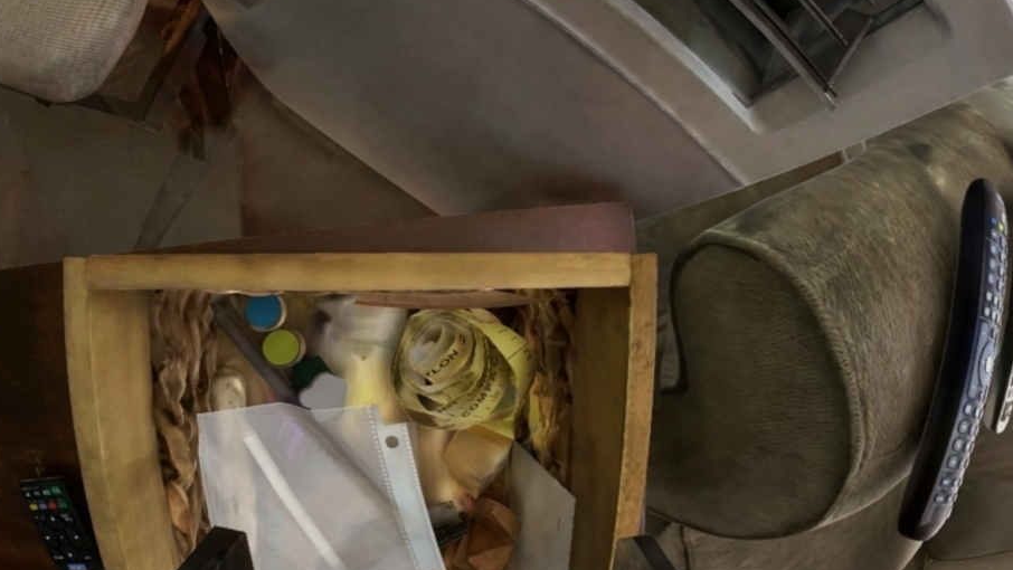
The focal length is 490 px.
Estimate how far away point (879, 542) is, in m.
0.48
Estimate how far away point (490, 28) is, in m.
0.23
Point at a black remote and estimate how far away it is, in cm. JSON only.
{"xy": [956, 407], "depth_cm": 14.2}
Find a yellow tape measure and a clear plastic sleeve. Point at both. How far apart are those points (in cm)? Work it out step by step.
Yellow tape measure: at (477, 361), depth ≈ 21.1 cm
Clear plastic sleeve: at (310, 493), depth ≈ 21.2 cm
Difference across the image ≈ 10.7 cm
Depth difference = 21.2 - 21.1 = 0.1 cm
Distance = sqrt(difference across the image^2 + depth difference^2) = sqrt(10.7^2 + 0.1^2) = 10.7 cm
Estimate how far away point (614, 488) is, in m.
0.15
